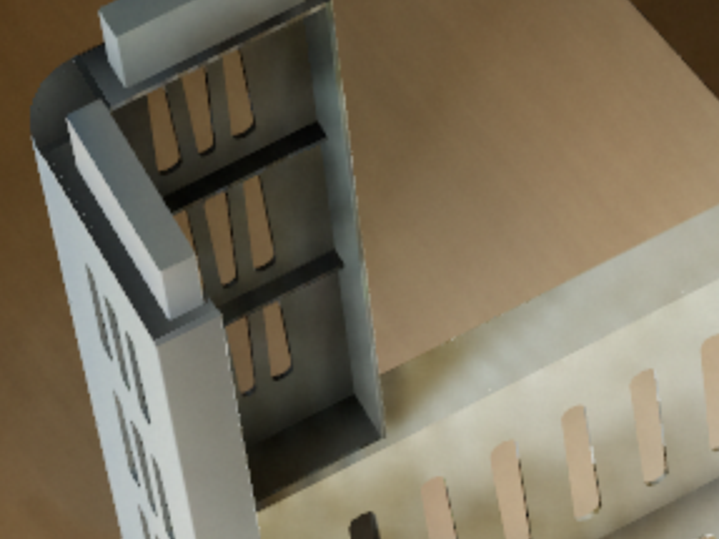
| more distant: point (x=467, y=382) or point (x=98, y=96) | point (x=467, y=382) |
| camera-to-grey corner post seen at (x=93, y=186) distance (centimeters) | 104 |
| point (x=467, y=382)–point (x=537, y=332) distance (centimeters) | 2 |
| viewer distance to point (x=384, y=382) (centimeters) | 123 |
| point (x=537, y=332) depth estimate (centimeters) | 123 |
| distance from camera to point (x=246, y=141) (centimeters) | 111 |
